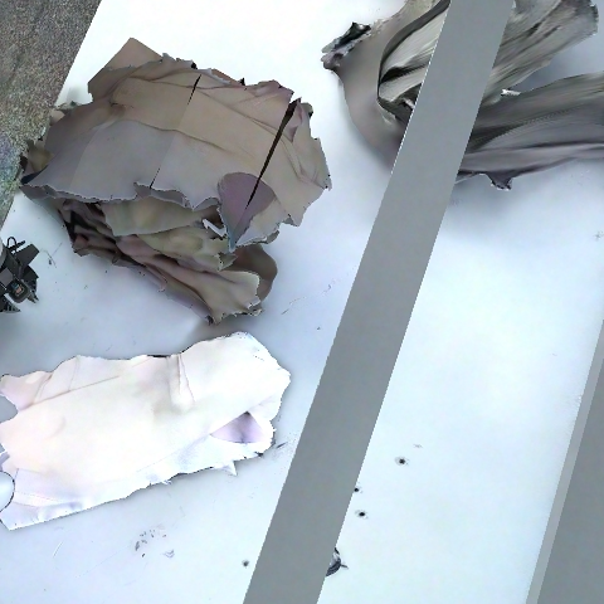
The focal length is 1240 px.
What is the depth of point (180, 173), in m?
2.174
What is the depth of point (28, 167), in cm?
249.7
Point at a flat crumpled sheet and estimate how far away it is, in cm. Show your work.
Position in the image: (167, 402)
Endpoints: (122, 358), (152, 484)
Size in pixels = sqrt((152 - 122)**2 + (484 - 358)**2) = 130 px
Actual size ~ 25.4 cm
Depth = focal length * actual size / size in pixels = 1240 * 25.4 / 130 = 242.3 cm
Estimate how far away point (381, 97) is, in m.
2.423
